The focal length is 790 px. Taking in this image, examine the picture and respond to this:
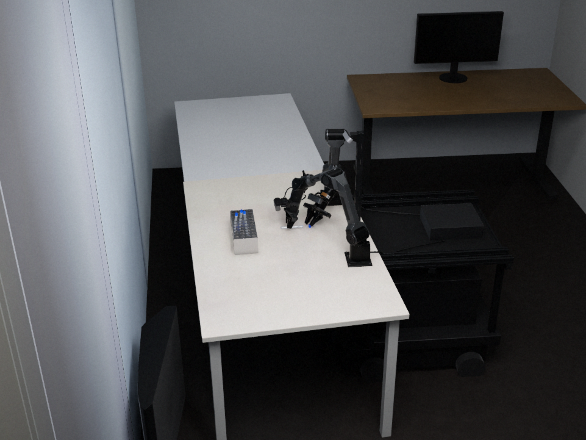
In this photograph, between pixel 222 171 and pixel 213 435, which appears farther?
pixel 222 171

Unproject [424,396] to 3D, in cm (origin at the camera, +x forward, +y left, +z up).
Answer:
(390.7, -64.7, -86.9)

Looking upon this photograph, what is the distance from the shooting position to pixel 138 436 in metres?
3.57

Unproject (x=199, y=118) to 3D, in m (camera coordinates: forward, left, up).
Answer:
(5.107, 0.602, 0.653)

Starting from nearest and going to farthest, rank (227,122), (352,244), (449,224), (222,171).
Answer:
(352,244)
(449,224)
(222,171)
(227,122)

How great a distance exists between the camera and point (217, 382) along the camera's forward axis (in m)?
3.33

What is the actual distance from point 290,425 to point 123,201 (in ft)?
4.31

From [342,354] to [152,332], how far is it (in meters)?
1.02

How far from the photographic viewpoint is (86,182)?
2.67 meters

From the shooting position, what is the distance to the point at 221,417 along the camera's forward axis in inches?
135.20

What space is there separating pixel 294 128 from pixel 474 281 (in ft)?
5.38

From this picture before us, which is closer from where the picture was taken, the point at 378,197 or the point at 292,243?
the point at 292,243

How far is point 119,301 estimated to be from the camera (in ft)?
10.56

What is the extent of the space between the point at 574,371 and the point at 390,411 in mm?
1106

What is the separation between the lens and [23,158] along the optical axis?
2089 mm

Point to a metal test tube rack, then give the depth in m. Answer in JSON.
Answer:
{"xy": [251, 246], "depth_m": 3.672}

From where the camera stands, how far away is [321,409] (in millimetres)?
3832

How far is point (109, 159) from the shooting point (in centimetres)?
324.5
